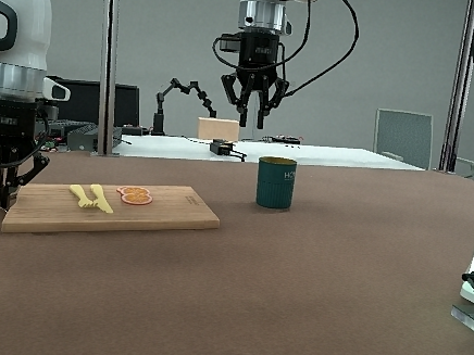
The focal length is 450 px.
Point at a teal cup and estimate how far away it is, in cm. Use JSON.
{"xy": [275, 188], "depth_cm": 93.5}
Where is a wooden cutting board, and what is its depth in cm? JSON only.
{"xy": [182, 202], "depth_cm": 86.1}
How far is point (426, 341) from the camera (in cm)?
48.7
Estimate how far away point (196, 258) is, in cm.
64.6
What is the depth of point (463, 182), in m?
1.51
